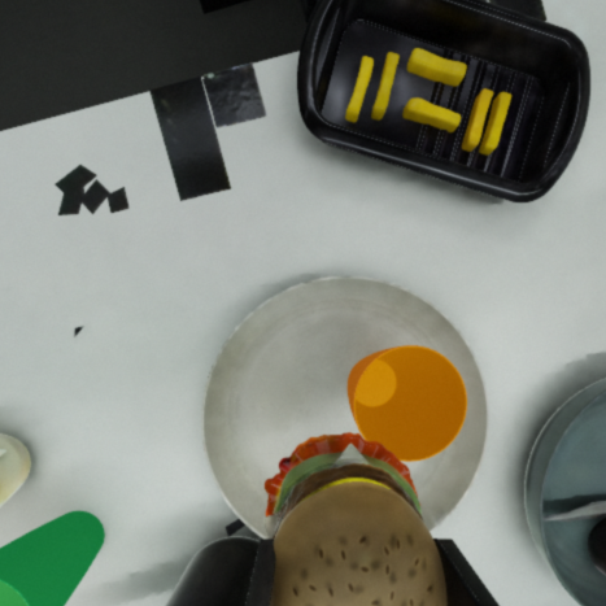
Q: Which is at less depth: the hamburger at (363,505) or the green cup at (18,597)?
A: The hamburger.
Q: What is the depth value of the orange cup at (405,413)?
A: 0.200 meters.
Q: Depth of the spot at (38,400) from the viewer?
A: 0.232 meters.
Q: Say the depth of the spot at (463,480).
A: 0.194 meters.
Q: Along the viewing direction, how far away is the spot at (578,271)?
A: 0.257 meters.
